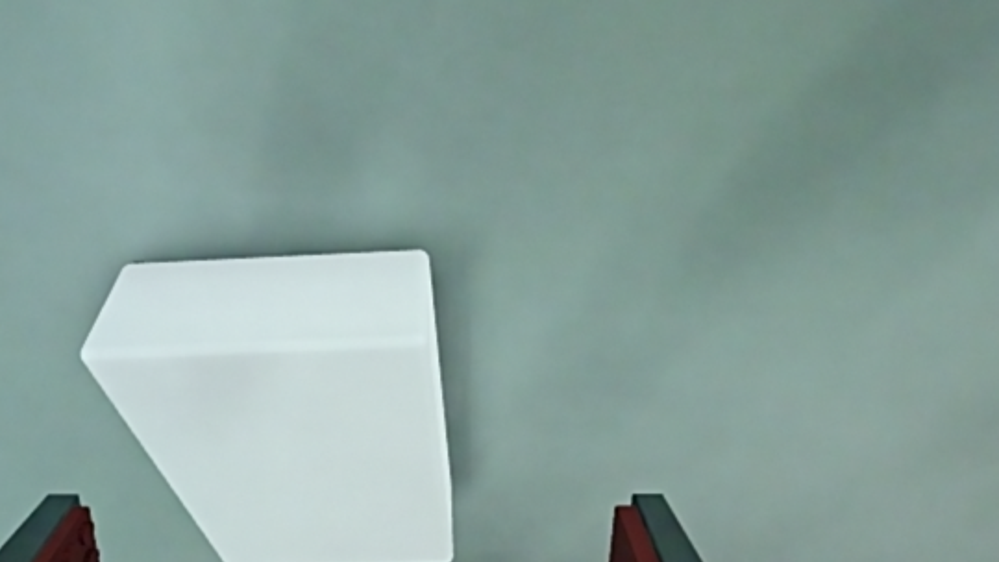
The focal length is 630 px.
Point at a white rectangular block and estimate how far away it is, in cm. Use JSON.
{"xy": [346, 431], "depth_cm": 13.5}
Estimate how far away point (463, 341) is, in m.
0.155
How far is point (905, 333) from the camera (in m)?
0.153
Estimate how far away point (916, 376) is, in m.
0.164
